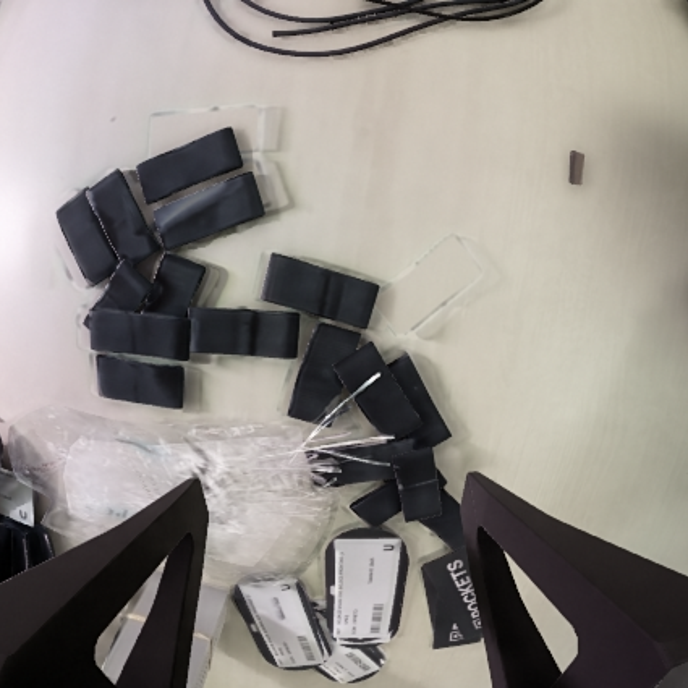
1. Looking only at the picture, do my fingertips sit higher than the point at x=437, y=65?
no
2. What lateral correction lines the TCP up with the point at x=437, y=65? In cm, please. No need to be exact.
6 to the right
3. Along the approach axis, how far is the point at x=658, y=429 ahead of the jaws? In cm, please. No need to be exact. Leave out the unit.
12
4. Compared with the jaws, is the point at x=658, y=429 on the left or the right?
right
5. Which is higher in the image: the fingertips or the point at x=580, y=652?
the fingertips
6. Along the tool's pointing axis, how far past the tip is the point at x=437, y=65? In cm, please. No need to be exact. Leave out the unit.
16
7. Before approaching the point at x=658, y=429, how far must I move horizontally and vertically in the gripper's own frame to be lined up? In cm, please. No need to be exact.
23 to the right, 7 down
